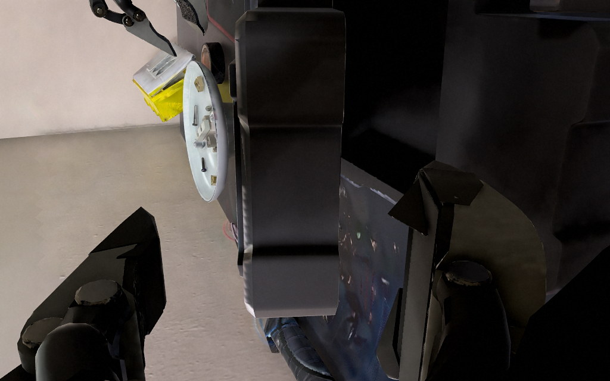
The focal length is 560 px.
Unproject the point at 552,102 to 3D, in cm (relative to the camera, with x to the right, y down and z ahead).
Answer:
(7.6, -2.7, 17.2)

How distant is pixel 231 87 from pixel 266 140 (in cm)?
1.7

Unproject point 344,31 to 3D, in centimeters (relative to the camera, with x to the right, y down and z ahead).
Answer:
(1.0, -4.0, 14.0)

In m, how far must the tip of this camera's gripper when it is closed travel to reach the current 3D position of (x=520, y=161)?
0.088

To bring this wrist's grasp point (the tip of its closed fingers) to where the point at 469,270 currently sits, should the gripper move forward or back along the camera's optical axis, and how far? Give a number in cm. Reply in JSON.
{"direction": "back", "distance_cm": 6.0}

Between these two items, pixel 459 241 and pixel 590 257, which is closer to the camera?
pixel 459 241

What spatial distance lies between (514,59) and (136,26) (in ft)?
1.263

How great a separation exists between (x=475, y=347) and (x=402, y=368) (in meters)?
0.069

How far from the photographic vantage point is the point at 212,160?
1.910 feet

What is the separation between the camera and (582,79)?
0.161 metres

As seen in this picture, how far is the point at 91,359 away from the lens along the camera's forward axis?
7.5 cm

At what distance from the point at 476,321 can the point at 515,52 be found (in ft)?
0.417

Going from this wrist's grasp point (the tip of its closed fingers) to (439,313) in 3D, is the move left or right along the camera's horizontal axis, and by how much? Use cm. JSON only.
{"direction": "right", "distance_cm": 3.1}

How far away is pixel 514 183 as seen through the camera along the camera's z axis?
7.53 inches

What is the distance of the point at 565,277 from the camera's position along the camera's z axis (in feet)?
0.594

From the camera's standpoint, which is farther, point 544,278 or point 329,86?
point 329,86

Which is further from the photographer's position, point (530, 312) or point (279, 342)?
point (279, 342)

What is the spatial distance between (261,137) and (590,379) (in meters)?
0.137

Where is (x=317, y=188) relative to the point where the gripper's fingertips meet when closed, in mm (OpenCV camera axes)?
(11, -14, 1)

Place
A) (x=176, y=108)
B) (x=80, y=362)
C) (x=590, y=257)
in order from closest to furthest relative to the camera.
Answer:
1. (x=80, y=362)
2. (x=590, y=257)
3. (x=176, y=108)

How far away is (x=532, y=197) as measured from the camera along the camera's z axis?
185mm

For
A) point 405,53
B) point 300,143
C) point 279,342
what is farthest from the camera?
point 279,342

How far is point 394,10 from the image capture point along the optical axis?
0.291m

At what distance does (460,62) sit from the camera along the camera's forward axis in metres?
0.209

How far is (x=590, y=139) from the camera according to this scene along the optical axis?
173 millimetres

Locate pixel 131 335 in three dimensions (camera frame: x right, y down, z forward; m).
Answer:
(-0.032, 0.026, 0.102)
